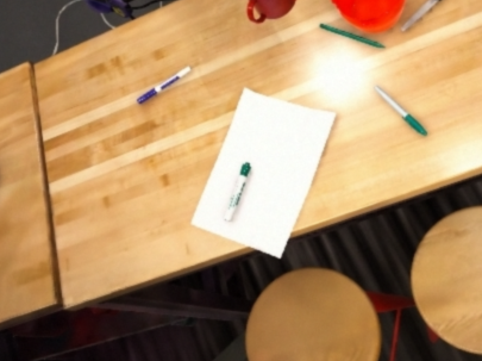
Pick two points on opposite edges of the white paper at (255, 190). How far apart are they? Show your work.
Real span ≈ 29.3 cm
Edge pixels: (235, 241), (291, 102)
Apparent span = √((291 - 235)² + (241 - 102)²) = 150 px
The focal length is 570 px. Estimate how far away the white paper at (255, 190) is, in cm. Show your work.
Distance from the camera = focal length × real span / apparent span = 570 × 29.3 / 150 = 111.3 cm
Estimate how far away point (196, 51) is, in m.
1.214
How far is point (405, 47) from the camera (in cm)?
108.3
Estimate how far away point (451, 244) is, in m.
1.288
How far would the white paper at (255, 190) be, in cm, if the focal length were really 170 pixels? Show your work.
Distance from the camera = focal length × real span / apparent span = 170 × 29.3 / 150 = 33.2 cm
